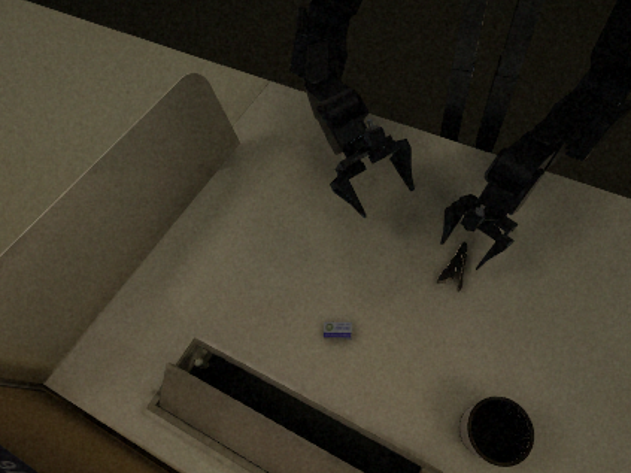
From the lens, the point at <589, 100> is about 63.0 cm away.
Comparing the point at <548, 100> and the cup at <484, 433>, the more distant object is the point at <548, 100>.
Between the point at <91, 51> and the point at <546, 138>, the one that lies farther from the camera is the point at <91, 51>.
